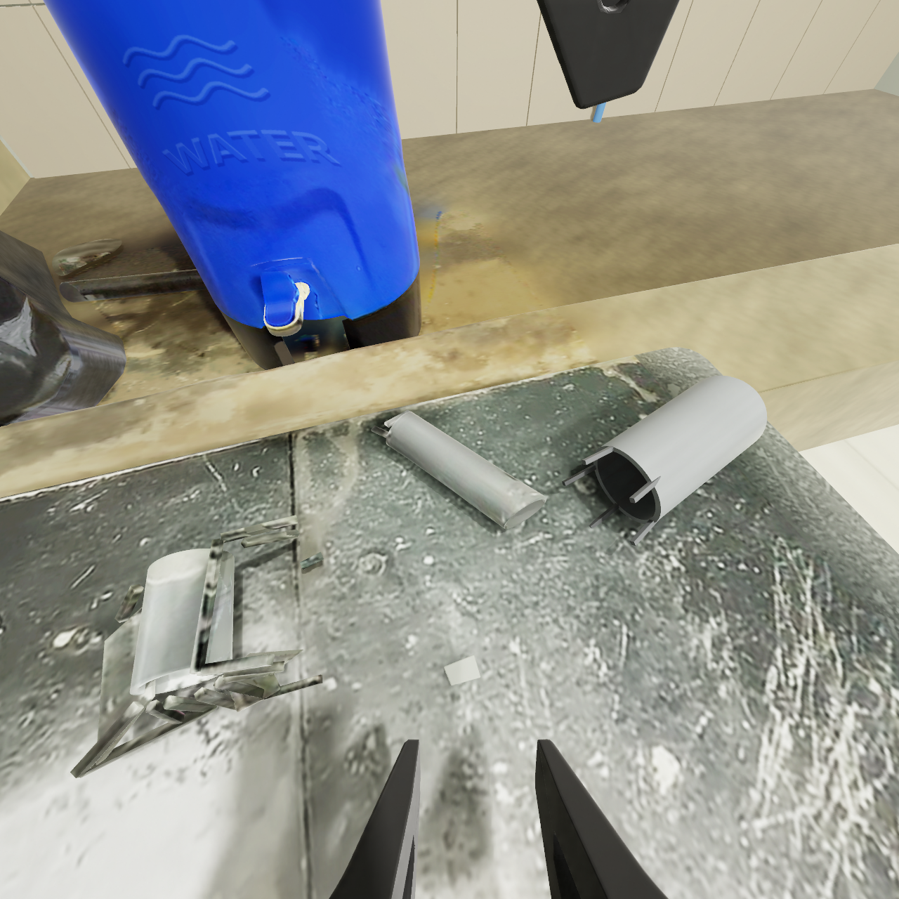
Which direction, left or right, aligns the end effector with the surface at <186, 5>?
left
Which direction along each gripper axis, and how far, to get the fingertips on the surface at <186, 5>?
16.1 centimeters to the left, 29.8 centimeters up, 19.9 centimeters forward
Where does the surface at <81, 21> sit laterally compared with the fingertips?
23.5 centimeters to the left
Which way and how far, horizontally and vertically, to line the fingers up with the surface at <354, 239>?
9.7 centimeters to the left, 20.8 centimeters up
